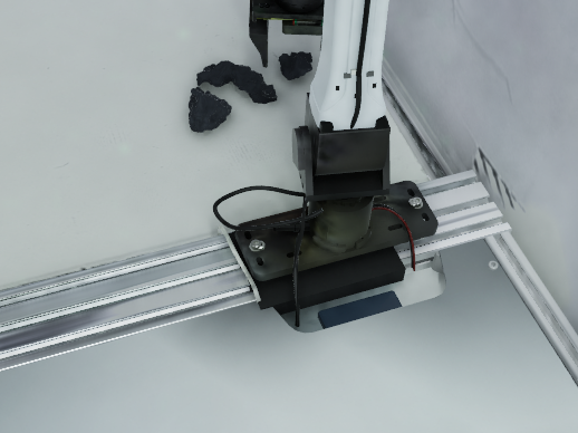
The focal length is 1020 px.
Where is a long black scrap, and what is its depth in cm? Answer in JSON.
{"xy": [220, 77], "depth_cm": 120.3}
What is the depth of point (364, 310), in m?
1.023
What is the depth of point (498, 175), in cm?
109.0
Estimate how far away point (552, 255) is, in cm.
102.4
